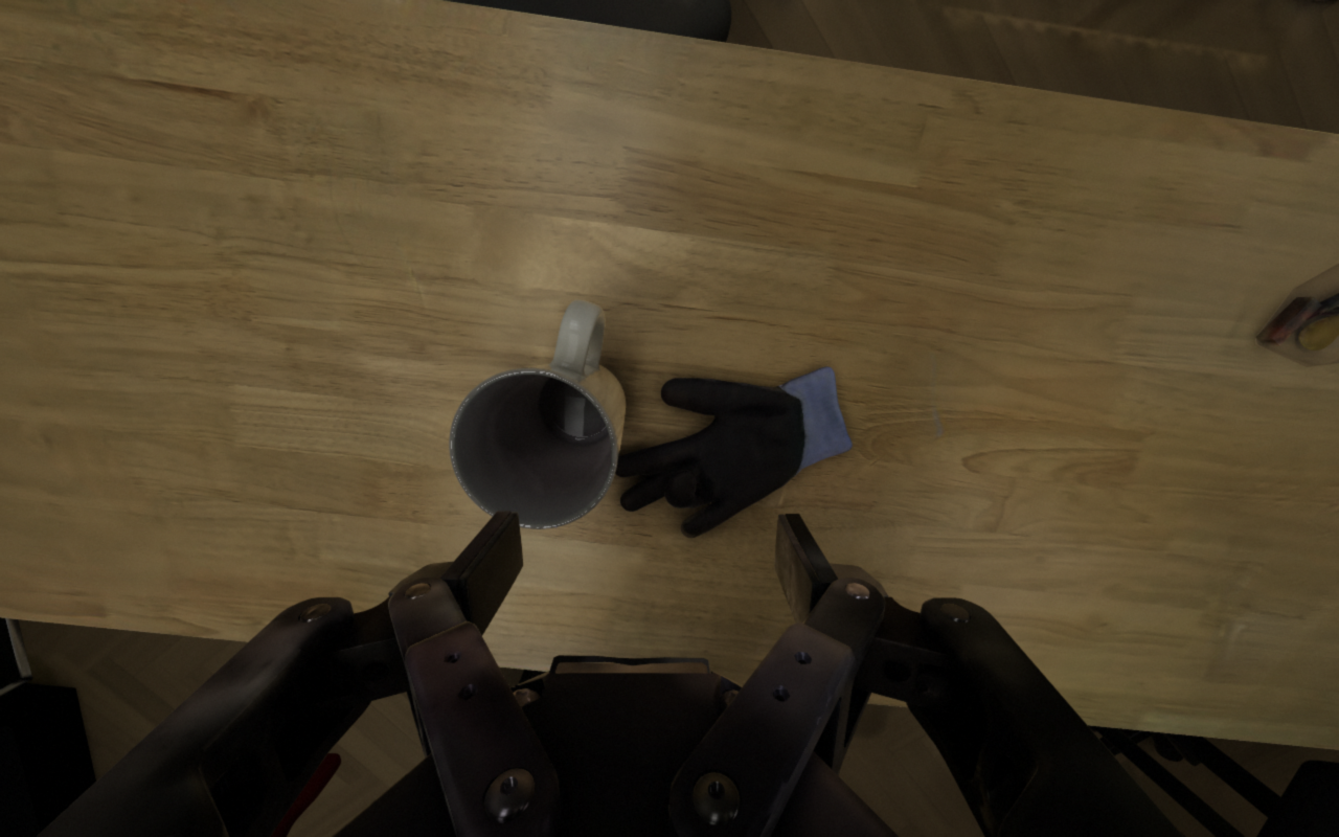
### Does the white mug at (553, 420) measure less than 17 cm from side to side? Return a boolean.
true

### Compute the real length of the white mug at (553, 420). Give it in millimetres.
I'd put the white mug at (553, 420) at 120 mm.

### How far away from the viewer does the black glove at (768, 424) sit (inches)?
Approximately 12.7 in.

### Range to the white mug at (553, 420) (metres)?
I'd say 0.329 m.

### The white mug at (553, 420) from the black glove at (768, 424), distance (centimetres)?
Roughly 16.6 cm in a straight line.

